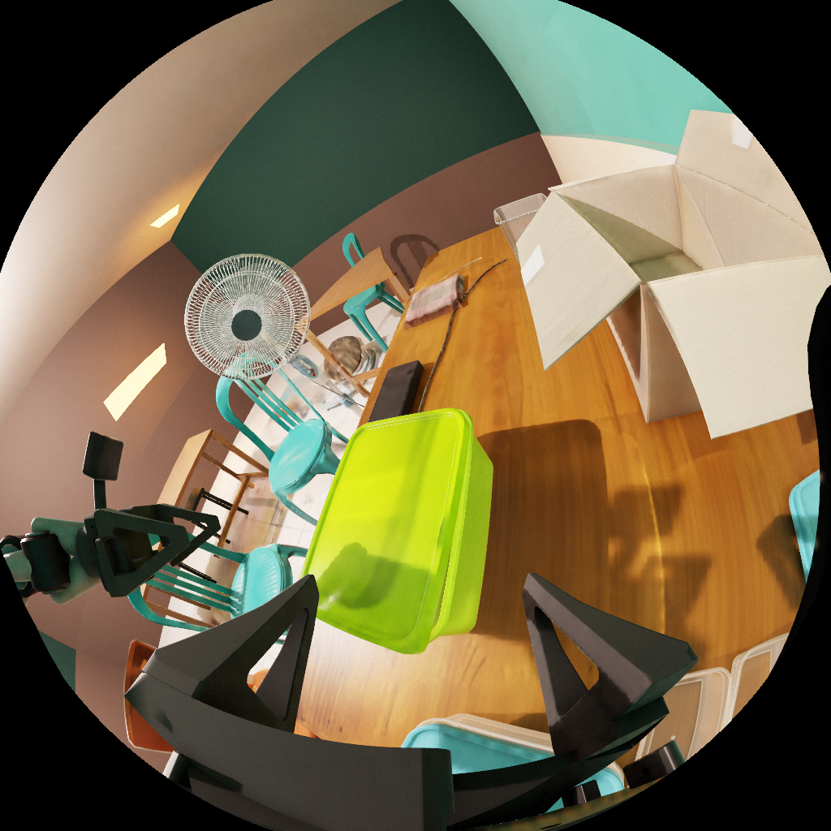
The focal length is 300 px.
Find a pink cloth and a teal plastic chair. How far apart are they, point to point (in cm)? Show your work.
Pink cloth: at (424, 306), depth ≈ 70.0 cm
Teal plastic chair: at (267, 564), depth ≈ 96.4 cm
Difference across the image ≈ 101.9 cm
Depth difference = 96.4 − 70.0 = 26.4 cm
Straight-line distance = √(difference across the image² + depth difference²) = √(101.9² + 26.4²) = 105.3 cm
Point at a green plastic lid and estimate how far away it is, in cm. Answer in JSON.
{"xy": [420, 467], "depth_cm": 28.4}
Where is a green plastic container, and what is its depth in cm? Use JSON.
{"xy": [479, 470], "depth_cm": 31.0}
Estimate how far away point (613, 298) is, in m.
0.19
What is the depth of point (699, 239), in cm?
28.7
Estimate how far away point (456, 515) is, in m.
0.24
